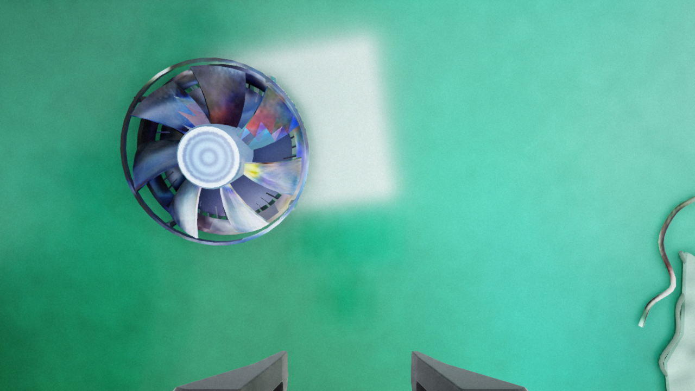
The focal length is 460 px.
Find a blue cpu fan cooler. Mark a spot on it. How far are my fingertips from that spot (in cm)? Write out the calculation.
Where the fingertips would meet: at (349, 365), depth ≈ 19.8 cm
Blue cpu fan cooler: at (221, 160), depth ≈ 21.6 cm
Ahead = object depth - fingertip depth = 21.6 - 19.8 = 1.8 cm
Right of the fingertips ≈ -6.0 cm
Down from the fingertips ≈ -9.0 cm
Straight-line distance = √(ahead² + right² + down²) = √(1.8² + (-6.0)² + (-9.0)²) = 11.0 cm
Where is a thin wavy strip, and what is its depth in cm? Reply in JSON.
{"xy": [668, 291], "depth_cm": 28.4}
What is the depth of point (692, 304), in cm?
28.4
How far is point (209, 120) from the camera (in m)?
0.245
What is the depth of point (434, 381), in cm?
15.3
